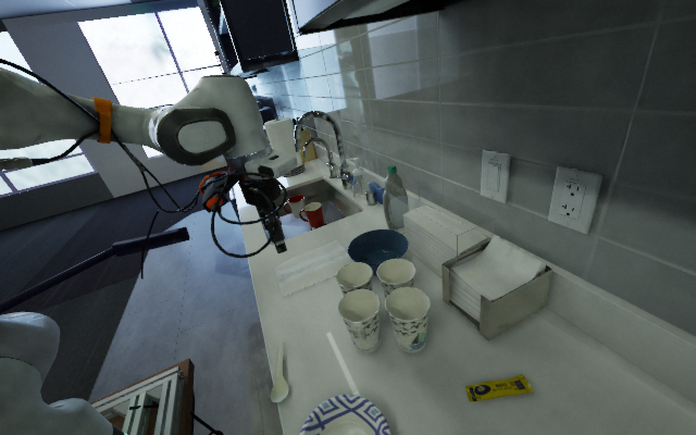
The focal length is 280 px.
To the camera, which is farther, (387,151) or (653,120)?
(387,151)

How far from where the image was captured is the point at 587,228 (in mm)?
498

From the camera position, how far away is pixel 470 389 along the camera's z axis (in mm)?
504

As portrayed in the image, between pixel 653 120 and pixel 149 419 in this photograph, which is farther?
pixel 149 419

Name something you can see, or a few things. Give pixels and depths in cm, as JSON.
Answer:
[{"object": "soap dispenser", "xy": [360, 177], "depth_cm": 122.9}, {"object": "paper cup", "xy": [363, 303], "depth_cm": 62.8}, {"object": "napkin holder", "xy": [519, 306], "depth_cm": 57.4}, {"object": "white napkin", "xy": [290, 281], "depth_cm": 85.2}, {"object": "large chrome faucet", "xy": [336, 131], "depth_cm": 128.1}]

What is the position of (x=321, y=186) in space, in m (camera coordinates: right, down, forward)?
(-0.157, -0.183, 1.676)

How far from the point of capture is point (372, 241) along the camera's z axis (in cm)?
90.5

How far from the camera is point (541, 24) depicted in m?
0.461

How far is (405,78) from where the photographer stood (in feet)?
2.716

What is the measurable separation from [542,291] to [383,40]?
0.798 meters

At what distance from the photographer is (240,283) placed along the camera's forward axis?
7.646 feet

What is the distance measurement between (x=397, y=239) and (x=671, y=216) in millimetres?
564

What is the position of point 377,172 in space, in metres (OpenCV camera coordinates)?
(0.127, -0.192, 1.211)

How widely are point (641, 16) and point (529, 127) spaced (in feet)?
0.658

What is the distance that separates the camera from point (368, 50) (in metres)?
0.957

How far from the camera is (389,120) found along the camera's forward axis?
0.982m

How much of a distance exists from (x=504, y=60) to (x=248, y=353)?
6.062 feet

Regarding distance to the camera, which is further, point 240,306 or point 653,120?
point 240,306
